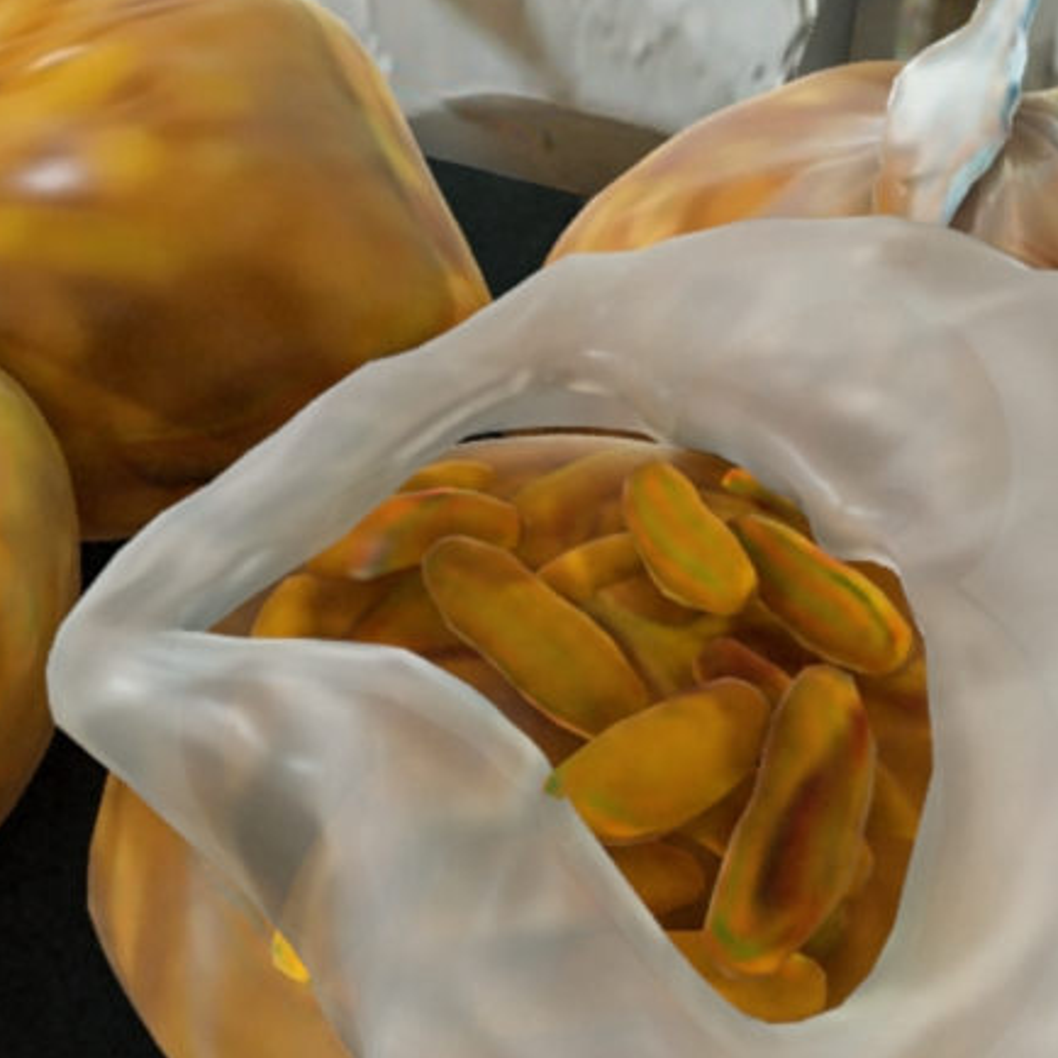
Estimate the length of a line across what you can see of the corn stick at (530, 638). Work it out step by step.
True span ≈ 1.3 cm
Edges: (500, 672), (565, 601)
Span in the image = sqrt((565 - 500)^2 + (672 - 601)^2) = 96 px
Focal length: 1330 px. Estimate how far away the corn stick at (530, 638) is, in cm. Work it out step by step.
Distance = focal length * true span / span in the image = 1330 * 1.3 / 96 = 18.0 cm
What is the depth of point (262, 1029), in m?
0.181
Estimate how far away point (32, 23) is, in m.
0.278
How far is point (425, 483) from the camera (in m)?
0.216
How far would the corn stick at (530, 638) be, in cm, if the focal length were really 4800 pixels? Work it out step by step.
Distance = focal length * true span / span in the image = 4800 * 1.3 / 96 = 65.0 cm
